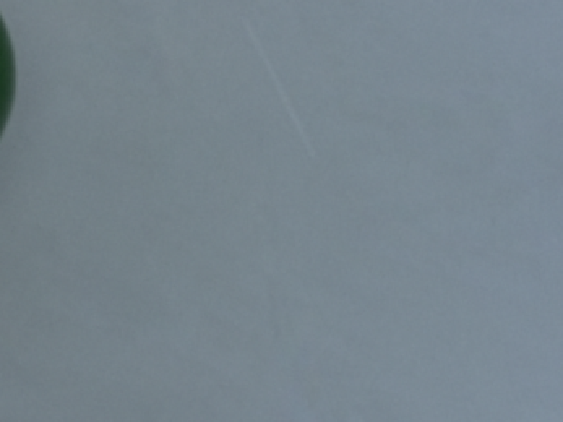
(1) please estimate depth for the spot at (260,156)
[millimetres] Return JSON.
Solution: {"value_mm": 372}
(2) please estimate depth for the spot at (223,189)
[millimetres] Return JSON.
Solution: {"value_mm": 365}
(3) please estimate depth for the spot at (534,224)
[millimetres] Return JSON.
Solution: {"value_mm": 385}
(4) please estimate depth for the spot at (494,116)
[millimetres] Return JSON.
Solution: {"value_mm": 400}
(5) please estimate depth for the spot at (96,226)
[millimetres] Return JSON.
Solution: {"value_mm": 350}
(6) please estimate depth for the spot at (198,228)
[millimetres] Return JSON.
Solution: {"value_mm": 357}
(7) I want to know how far the spot at (494,116) is from the spot at (96,226). [millimetres] Return JSON.
Solution: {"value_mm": 92}
(8) How far does the spot at (244,382) lie from the point of view of this shot? [millimetres] Return JSON.
Solution: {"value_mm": 340}
